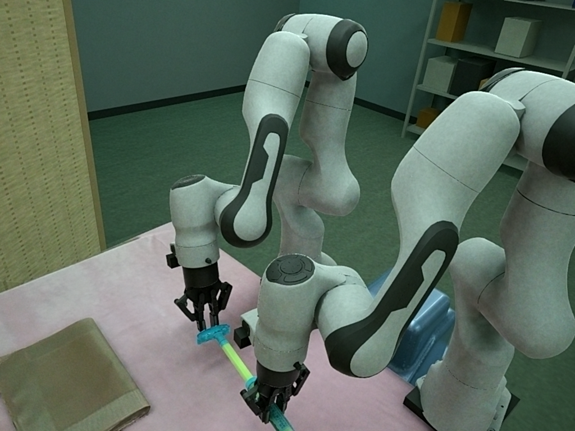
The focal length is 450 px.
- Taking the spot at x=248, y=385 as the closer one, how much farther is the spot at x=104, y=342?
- 7.1 inches
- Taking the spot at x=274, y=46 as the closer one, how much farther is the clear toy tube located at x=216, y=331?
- 5.2 inches
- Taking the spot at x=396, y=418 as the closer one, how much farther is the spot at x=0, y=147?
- 11.0 inches
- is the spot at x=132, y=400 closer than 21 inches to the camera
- No
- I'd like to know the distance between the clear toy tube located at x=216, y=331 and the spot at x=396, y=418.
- 17.0 inches
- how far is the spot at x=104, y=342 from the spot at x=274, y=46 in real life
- 29.9 inches
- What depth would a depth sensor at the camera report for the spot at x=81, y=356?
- 39.7 inches
